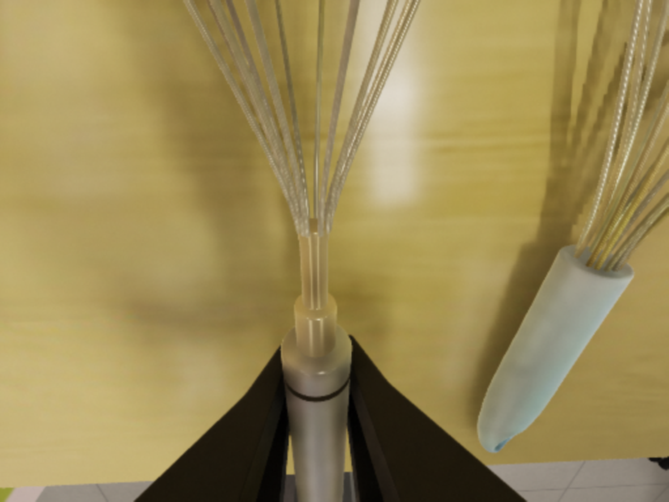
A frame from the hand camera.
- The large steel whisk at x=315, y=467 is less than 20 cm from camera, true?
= yes
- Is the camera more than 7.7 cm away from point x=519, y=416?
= yes
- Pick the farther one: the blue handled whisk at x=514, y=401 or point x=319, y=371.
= blue handled whisk at x=514, y=401
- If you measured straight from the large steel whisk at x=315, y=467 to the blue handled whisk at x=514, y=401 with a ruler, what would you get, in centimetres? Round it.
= 9
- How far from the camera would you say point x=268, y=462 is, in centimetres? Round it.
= 9
